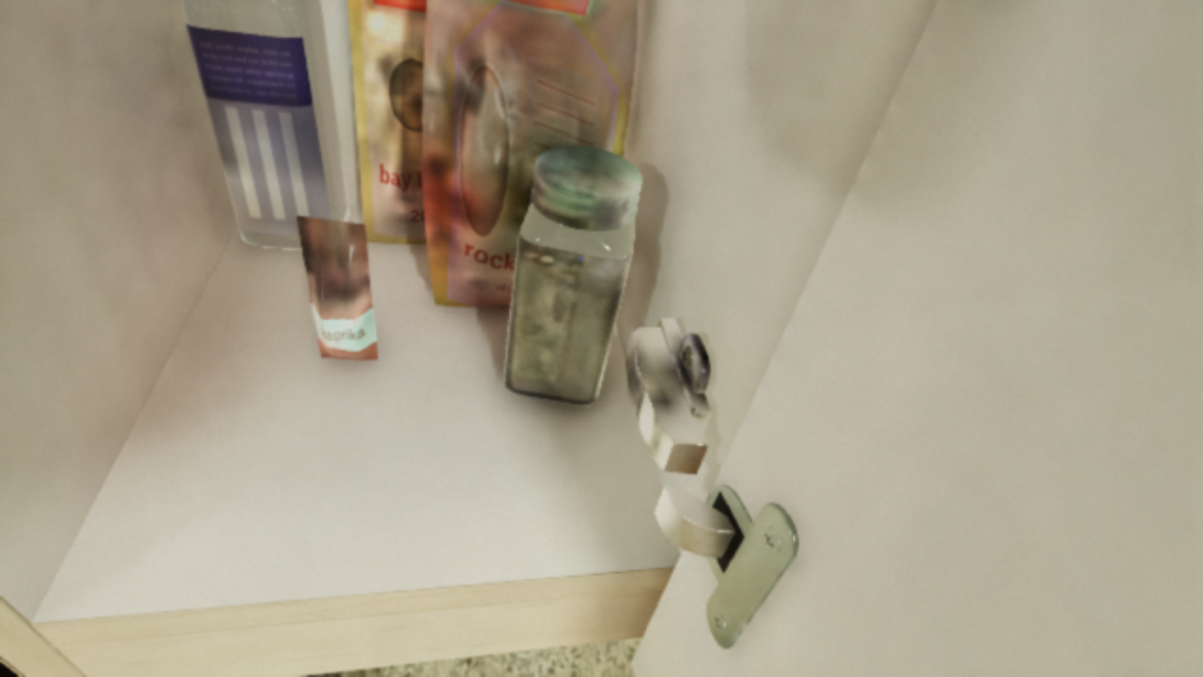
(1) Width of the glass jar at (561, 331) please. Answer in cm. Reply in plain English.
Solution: The physical width of the glass jar at (561, 331) comes out to 4.7cm.
